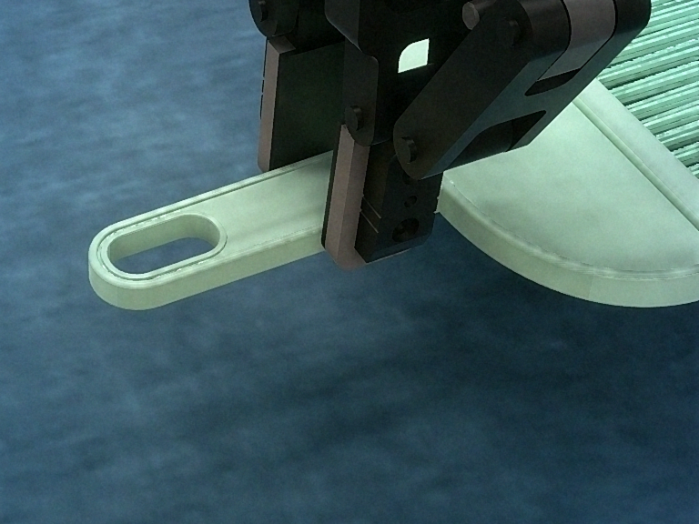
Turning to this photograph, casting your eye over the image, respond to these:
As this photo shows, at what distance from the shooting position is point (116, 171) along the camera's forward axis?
1.609 feet

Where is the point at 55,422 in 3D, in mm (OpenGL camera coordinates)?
(-65, -36, -427)

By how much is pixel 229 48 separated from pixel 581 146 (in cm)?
13.7

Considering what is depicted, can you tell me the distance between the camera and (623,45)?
32.9 centimetres

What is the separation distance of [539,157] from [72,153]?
0.436 feet

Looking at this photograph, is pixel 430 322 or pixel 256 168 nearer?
pixel 430 322

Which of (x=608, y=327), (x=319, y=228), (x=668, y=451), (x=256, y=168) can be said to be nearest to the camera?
(x=319, y=228)

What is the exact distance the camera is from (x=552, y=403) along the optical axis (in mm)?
441

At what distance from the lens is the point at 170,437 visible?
426 mm

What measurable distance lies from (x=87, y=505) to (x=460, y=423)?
0.09 meters

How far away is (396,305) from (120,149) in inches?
3.46

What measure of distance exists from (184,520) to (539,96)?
0.13 meters

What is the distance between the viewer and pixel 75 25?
53.5 cm

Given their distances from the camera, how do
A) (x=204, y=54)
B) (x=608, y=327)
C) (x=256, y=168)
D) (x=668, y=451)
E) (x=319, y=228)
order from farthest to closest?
(x=204, y=54) → (x=256, y=168) → (x=608, y=327) → (x=668, y=451) → (x=319, y=228)

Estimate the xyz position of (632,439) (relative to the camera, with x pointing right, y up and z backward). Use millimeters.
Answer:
(64, -40, -434)

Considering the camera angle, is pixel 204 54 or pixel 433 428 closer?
pixel 433 428

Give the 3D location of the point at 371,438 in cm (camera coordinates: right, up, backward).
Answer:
(0.5, -3.9, -43.0)

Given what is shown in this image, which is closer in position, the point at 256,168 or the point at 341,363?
the point at 341,363

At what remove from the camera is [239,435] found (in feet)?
1.40

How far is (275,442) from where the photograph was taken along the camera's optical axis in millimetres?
427

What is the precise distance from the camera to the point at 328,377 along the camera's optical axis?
1.451ft

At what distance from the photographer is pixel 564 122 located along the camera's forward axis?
43.4cm

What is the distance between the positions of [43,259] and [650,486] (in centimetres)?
15.4
